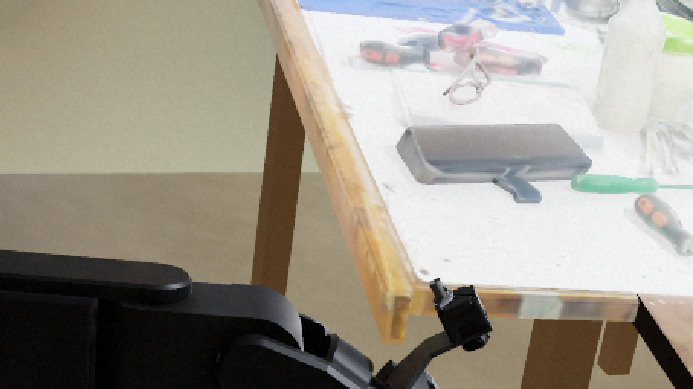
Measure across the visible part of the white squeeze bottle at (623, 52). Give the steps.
Real span: about 5.9 cm
Opposite edges: (603, 49), (660, 59)
Apparent span = sqrt((660 - 603)^2 + (59 - 49)^2) = 58 px
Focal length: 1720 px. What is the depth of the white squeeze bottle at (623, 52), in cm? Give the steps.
Distance = focal length * real span / apparent span = 1720 * 5.9 / 58 = 175.0 cm
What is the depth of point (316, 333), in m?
1.010
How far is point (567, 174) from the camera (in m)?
1.592
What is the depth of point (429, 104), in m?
1.669
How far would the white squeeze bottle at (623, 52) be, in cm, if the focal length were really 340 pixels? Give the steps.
Distance = focal length * real span / apparent span = 340 * 5.9 / 58 = 34.6 cm
